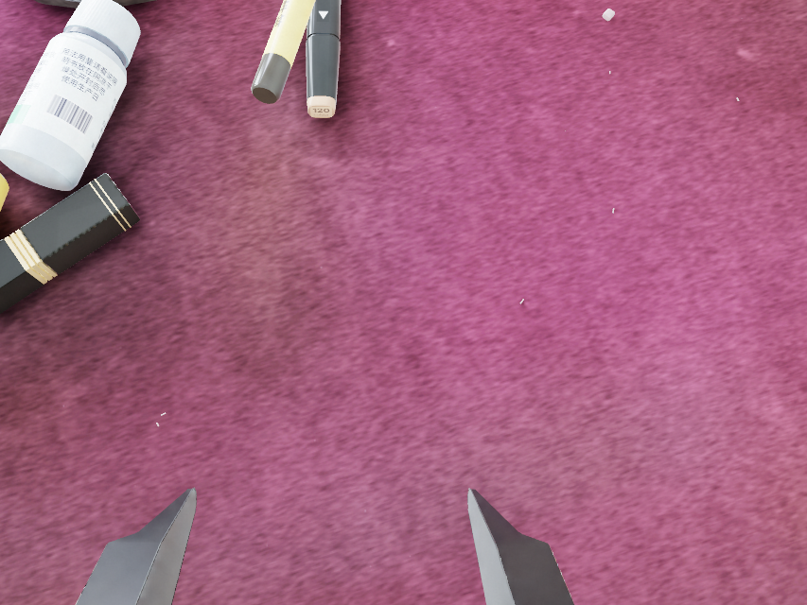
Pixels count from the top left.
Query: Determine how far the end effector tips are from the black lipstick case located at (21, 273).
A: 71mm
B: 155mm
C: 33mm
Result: B
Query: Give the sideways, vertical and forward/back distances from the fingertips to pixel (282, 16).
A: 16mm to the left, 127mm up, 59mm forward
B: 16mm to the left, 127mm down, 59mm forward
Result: A
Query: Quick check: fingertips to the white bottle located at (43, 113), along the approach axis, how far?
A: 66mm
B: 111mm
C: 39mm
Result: B
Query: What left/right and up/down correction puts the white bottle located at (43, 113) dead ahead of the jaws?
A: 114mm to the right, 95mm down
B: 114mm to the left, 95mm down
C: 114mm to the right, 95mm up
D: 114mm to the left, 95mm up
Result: D
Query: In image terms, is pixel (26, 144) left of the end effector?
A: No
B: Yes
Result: B
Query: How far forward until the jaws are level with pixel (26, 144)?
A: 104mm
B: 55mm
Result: A
